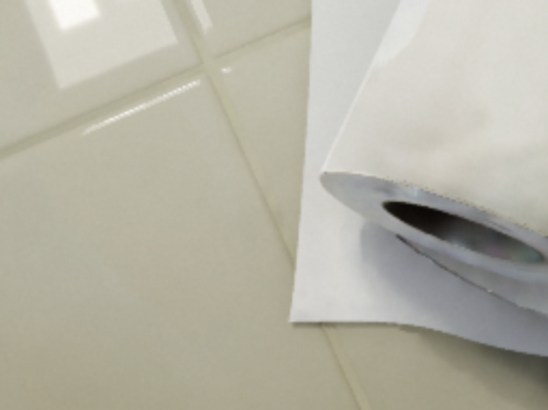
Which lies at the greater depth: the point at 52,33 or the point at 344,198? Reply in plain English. Seen from the camera, of the point at 52,33 and the point at 344,198 the further one is the point at 52,33.
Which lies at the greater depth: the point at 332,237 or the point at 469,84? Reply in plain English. Seen from the camera, of the point at 332,237 and the point at 469,84 the further one is the point at 332,237.
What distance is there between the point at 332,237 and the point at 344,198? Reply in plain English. distance from the point at 332,237 to the point at 344,198 is roughly 2.7 centimetres
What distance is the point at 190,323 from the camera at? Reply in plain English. From the viewpoint of this photo, the point at 190,323 is 28.9 centimetres away.
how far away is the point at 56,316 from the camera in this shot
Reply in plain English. The point at 56,316 has a depth from the camera of 29.3 centimetres.
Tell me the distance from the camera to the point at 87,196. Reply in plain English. The point at 87,196 sits 30.0 centimetres from the camera.
